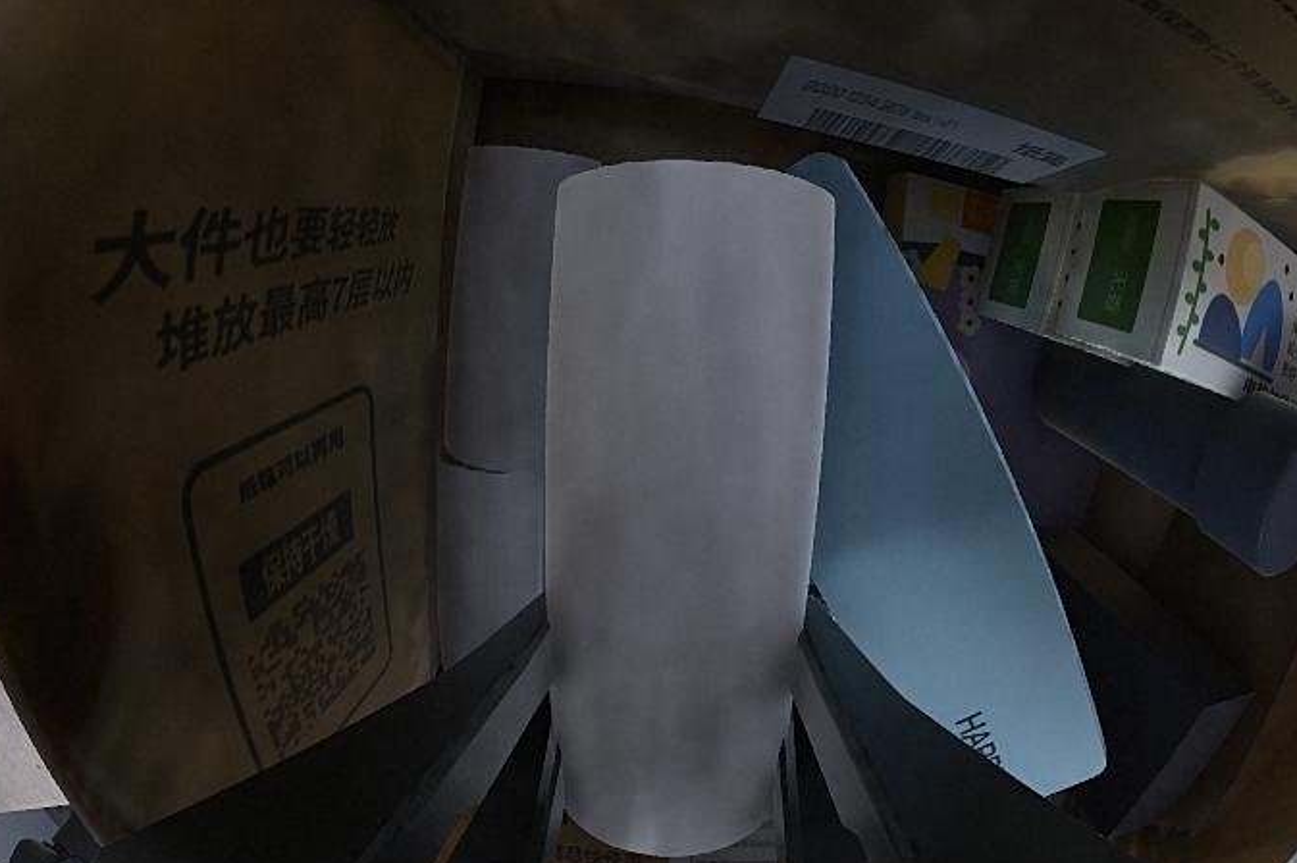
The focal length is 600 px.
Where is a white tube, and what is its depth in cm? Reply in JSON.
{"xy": [696, 667], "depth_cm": 6.8}
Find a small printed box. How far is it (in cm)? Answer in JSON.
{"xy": [1211, 274], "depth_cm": 10.4}
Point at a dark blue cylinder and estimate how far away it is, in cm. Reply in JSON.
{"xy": [1232, 482], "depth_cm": 10.4}
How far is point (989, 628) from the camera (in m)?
0.102
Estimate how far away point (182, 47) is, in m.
0.047
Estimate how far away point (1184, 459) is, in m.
0.124
